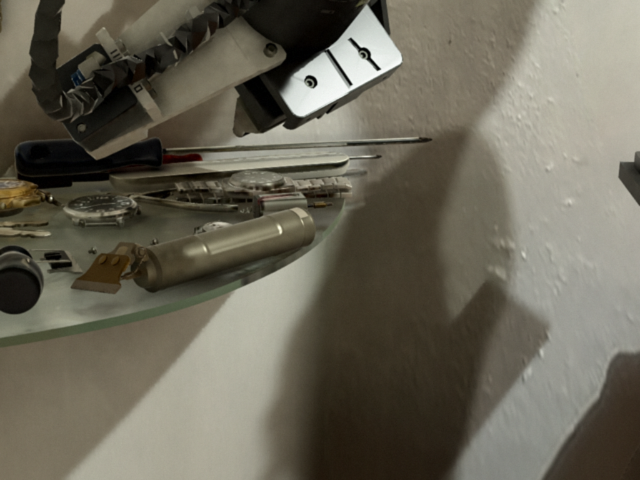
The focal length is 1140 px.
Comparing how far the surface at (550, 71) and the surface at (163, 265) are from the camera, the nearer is the surface at (163, 265).
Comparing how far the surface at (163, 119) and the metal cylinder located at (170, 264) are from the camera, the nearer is the surface at (163, 119).
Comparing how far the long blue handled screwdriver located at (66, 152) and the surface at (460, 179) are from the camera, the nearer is the long blue handled screwdriver located at (66, 152).
